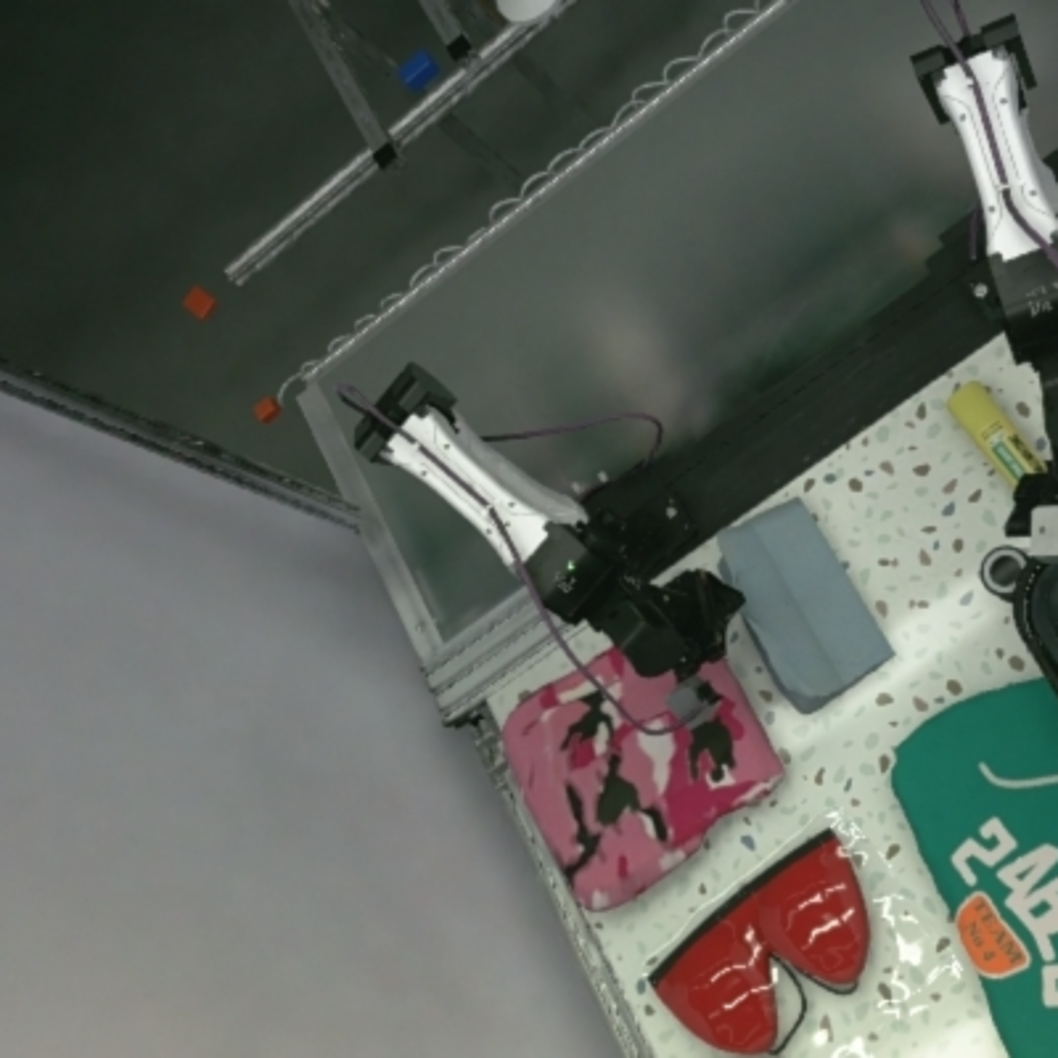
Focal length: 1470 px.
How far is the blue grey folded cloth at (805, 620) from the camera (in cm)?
167.1
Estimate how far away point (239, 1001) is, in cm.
117.7
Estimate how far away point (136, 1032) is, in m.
1.06
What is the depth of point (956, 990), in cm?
149.1
